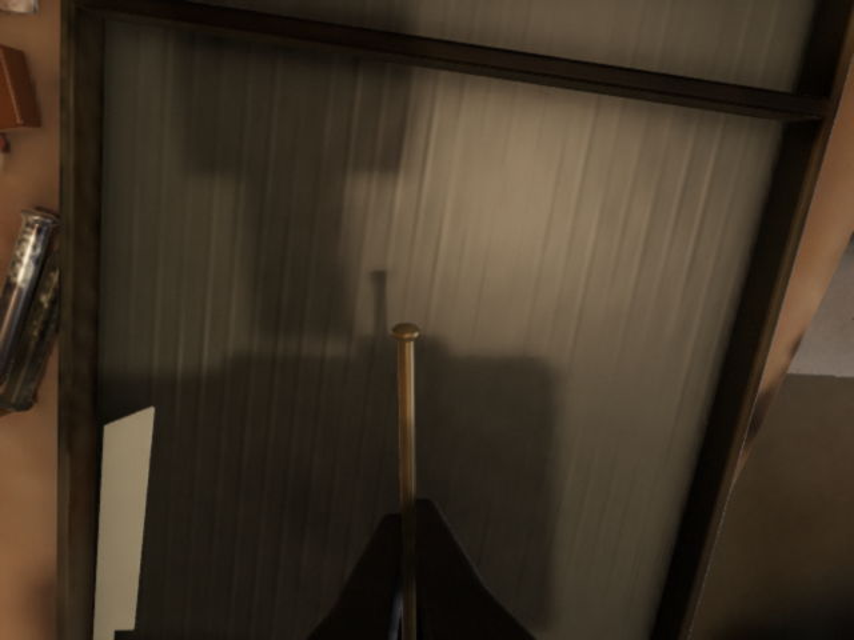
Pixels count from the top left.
Measured against the claw, the pale grey strip at pixel [122, 542] lies left.
To face the silver metal cylinder at pixel [14, 298] head-on, the arm should shift in its camera frame up.
The off-center distance of the silver metal cylinder at pixel [14, 298] from the gripper centerline is 8 cm left.
The up/down offset of the pale grey strip at pixel [122, 542] from the tool axis, in the end effector's frame, is 3 cm down.
